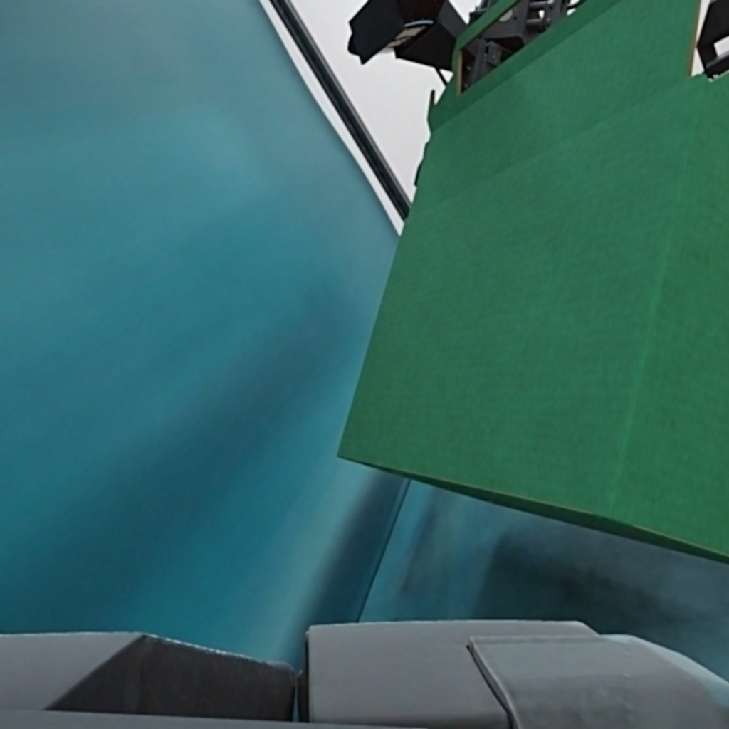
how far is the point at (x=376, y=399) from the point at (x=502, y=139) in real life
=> 157mm
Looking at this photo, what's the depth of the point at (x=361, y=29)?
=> 432mm
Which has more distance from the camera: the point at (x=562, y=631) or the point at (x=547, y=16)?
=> The point at (x=547, y=16)
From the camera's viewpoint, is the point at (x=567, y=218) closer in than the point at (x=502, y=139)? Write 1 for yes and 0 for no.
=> 1
